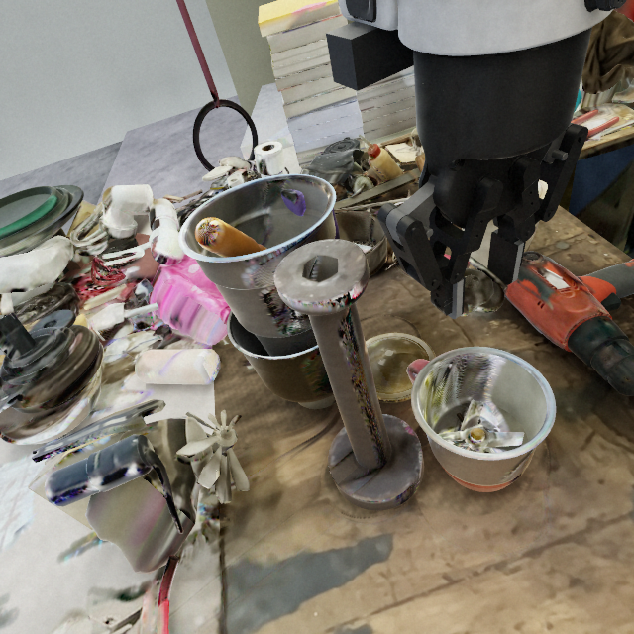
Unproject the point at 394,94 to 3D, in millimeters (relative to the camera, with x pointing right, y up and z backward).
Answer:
(215, 614, -1197)

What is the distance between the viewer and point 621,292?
0.511 m

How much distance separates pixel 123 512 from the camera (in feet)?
1.274

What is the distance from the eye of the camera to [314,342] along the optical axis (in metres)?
0.442

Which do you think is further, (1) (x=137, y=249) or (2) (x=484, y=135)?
(1) (x=137, y=249)

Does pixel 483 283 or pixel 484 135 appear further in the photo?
pixel 483 283

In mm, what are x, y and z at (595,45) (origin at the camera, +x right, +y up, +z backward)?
(502, 489, -780)

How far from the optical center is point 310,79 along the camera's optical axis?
91.1 cm

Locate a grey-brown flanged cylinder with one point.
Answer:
(382,448)

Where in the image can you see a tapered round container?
[523,406]

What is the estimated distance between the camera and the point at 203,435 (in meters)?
0.421

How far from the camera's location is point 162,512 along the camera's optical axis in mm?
375

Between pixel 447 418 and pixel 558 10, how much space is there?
1.167 ft

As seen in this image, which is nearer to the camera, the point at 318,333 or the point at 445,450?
the point at 318,333

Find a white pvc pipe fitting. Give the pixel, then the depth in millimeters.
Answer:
(267, 156), 694 millimeters

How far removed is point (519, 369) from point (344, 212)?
44.9 centimetres

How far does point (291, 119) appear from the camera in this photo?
0.951m

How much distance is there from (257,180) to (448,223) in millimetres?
240

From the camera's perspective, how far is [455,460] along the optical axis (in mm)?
360

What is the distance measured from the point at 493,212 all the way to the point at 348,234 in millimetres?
527
